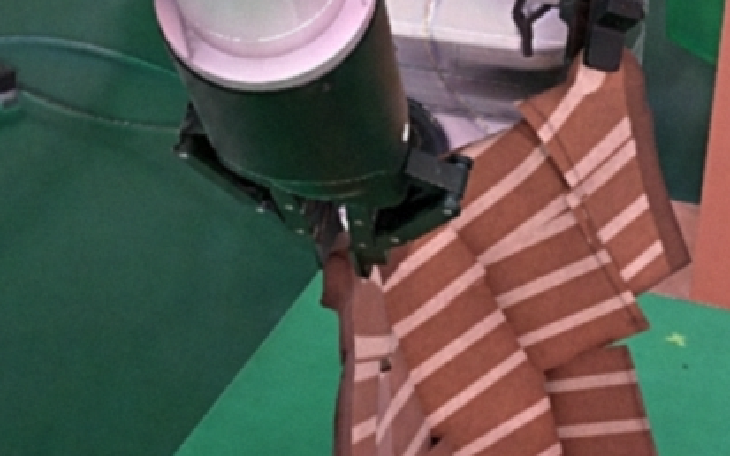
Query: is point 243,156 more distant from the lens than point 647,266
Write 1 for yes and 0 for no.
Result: 0
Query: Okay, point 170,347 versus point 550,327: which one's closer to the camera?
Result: Point 550,327.
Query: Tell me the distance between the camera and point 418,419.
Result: Roughly 955 mm.
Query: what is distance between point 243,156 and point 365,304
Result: Roughly 207 mm.
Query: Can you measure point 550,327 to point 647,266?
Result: Roughly 64 mm.
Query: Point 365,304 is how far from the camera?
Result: Roughly 782 mm.
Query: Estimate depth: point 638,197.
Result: Roughly 970 mm.
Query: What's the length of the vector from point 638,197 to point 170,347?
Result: Roughly 1604 mm.
